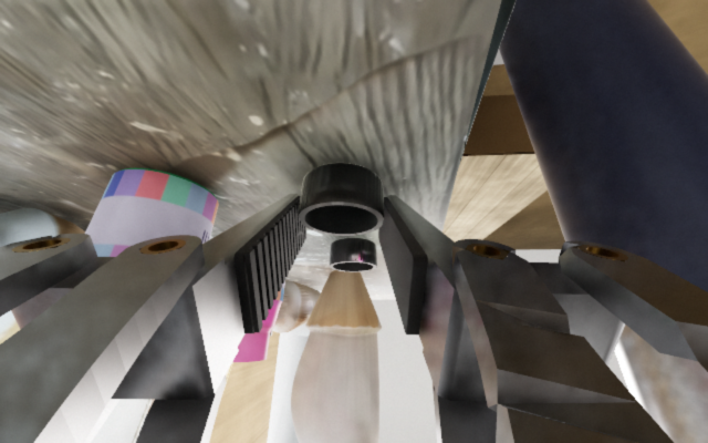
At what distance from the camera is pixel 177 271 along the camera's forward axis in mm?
33

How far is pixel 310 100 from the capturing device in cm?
6.8

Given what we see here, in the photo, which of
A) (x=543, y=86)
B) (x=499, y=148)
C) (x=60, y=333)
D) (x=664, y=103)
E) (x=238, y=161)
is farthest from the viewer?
(x=499, y=148)

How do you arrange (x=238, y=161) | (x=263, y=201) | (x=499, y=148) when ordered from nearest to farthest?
(x=238, y=161)
(x=263, y=201)
(x=499, y=148)

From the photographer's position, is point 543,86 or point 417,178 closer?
point 417,178

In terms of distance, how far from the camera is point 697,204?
0.226m

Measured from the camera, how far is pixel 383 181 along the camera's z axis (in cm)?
10.5

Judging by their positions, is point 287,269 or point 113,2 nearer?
point 113,2

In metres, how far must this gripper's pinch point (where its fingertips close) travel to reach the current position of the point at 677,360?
0.343

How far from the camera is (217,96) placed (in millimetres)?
67

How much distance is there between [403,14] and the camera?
0.049m

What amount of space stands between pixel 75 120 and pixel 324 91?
0.079 meters

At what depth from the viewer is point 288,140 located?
3.25 inches

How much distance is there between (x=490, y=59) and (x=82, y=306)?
0.127m

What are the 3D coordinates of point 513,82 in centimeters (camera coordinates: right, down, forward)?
(29.3, -25.4, 44.5)

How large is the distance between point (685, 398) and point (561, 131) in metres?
0.304

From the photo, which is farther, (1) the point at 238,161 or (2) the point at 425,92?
(1) the point at 238,161

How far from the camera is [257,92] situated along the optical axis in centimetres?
6.6

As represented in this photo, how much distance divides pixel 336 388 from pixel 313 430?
0.113ft

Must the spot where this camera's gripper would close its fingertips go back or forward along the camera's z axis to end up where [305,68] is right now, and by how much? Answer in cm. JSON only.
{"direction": "back", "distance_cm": 5.3}

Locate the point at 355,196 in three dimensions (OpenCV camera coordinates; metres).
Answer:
(0.001, -0.009, 0.086)

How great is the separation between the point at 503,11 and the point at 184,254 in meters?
0.113

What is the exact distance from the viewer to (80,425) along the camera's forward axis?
0.017 metres

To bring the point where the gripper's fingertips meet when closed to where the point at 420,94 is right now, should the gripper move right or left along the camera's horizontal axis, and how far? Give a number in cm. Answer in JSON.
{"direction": "right", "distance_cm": 2.3}

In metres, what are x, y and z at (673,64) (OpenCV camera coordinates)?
(0.364, -0.179, 0.277)

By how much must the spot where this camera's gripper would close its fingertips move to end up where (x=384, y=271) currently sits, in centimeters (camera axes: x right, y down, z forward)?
(4.1, 6.1, 17.2)

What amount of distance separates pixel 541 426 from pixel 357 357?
0.236 m
